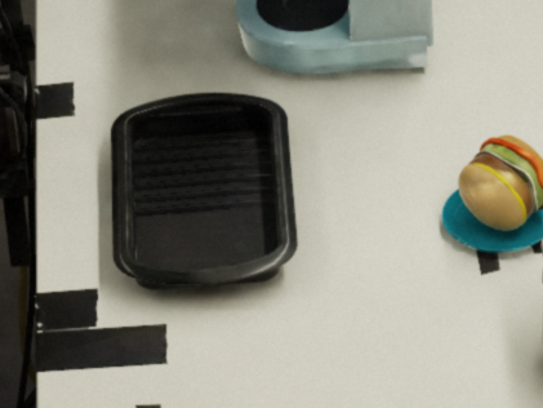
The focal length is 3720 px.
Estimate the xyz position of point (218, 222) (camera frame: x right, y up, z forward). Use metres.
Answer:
(-0.045, -0.016, 3.184)

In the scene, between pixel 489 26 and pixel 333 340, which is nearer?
pixel 333 340

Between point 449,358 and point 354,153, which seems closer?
point 449,358

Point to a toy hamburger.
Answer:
(504, 200)

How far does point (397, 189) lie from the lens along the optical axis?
3.208 meters

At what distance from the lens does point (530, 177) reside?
10.206 feet

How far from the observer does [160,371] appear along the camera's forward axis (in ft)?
9.987

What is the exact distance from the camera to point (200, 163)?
3.249 metres

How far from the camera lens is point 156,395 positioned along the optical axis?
3.021m

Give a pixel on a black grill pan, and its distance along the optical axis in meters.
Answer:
(204, 162), 3.250 meters

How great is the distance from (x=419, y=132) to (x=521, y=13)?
0.195 metres

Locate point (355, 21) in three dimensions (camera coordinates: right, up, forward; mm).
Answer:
(74, 162, 3293)

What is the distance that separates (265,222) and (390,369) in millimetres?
220

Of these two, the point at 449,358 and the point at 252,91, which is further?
the point at 252,91

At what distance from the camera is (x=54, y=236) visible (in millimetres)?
3187

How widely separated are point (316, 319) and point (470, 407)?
0.555 ft

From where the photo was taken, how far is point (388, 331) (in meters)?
3.065

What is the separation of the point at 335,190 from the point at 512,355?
266 mm

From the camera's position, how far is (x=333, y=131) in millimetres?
3277
